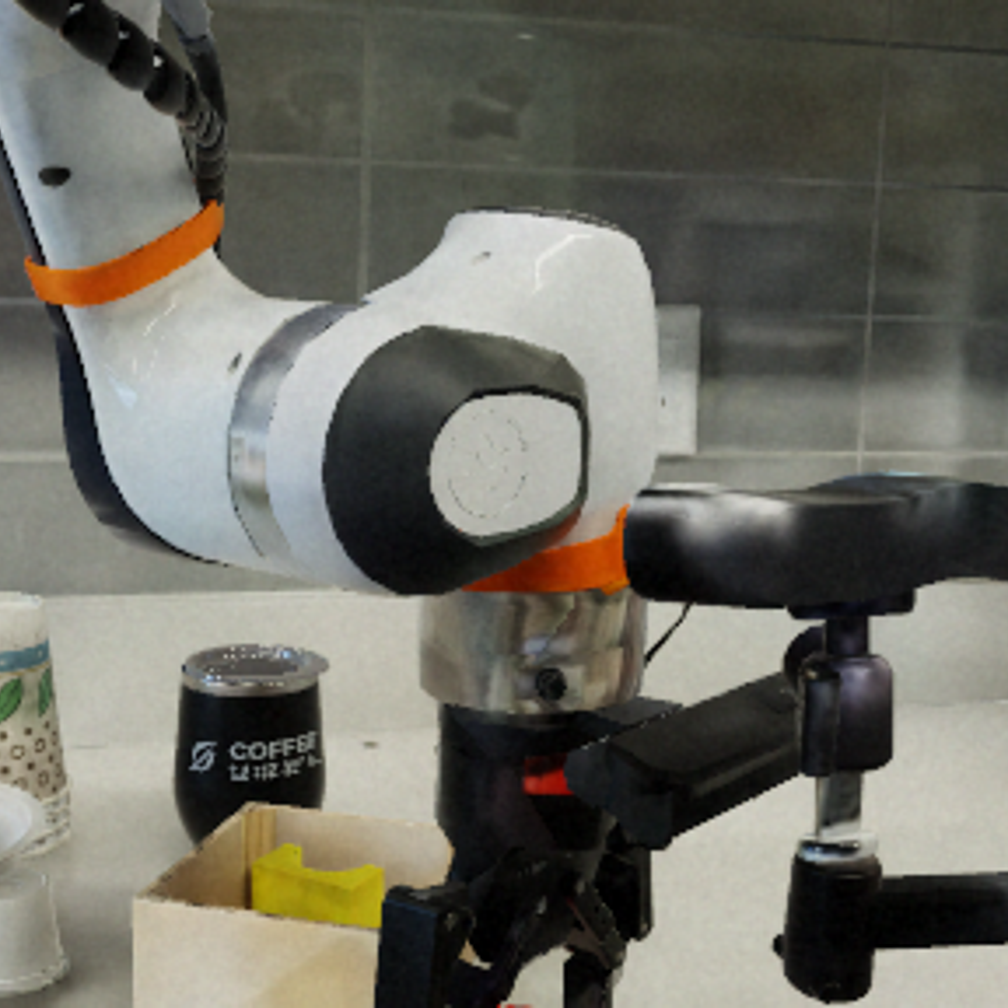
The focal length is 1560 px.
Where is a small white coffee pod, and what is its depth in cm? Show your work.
Location: (8, 925)
Opposite edges: (15, 868), (15, 993)
Size in pixels = 993 - 868 = 125 px
Real size ≈ 5.9 cm
Distance from the camera = focal length × real size / size in pixels = 1560 × 5.9 / 125 = 73.6 cm
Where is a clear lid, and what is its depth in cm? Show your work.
Location: (208, 666)
Opposite edges: (185, 665), (329, 665)
Size in pixels = 329 - 185 = 144 px
Real size ≈ 8.1 cm
Distance from the camera = focal length × real size / size in pixels = 1560 × 8.1 / 144 = 87.8 cm
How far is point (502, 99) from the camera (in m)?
1.12
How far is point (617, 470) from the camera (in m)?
0.55
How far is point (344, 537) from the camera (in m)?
0.47
